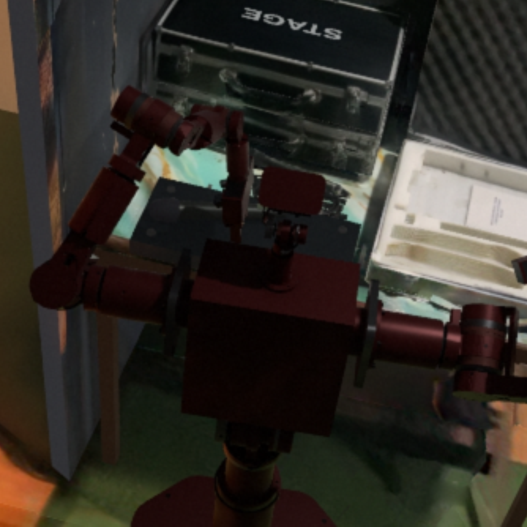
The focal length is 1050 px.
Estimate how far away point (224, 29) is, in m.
2.551
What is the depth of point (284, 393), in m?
1.920
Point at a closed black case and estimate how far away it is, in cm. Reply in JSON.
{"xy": [333, 67], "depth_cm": 249.7}
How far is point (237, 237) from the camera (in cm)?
228.6
